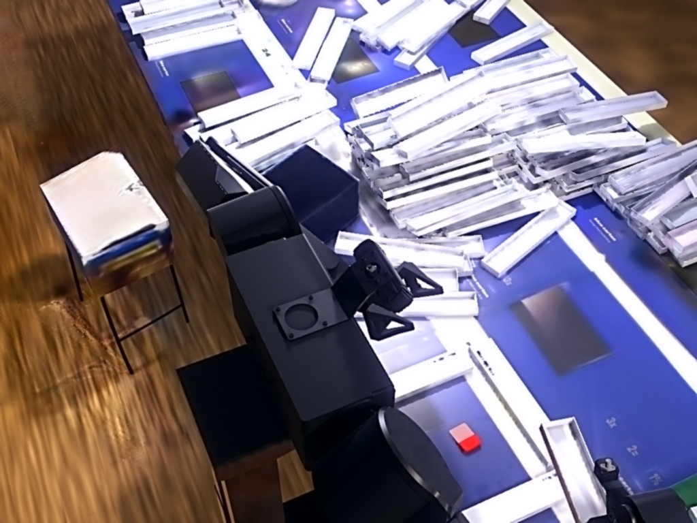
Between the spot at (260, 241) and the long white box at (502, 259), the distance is 1.0 metres.
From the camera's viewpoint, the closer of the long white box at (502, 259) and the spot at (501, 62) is the long white box at (502, 259).
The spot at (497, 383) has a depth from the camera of 1.7 metres.
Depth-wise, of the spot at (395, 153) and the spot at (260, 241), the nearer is the spot at (260, 241).
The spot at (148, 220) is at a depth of 2.2 metres.
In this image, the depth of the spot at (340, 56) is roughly 2.5 metres.
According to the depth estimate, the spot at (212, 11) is 2.5 metres from the camera.
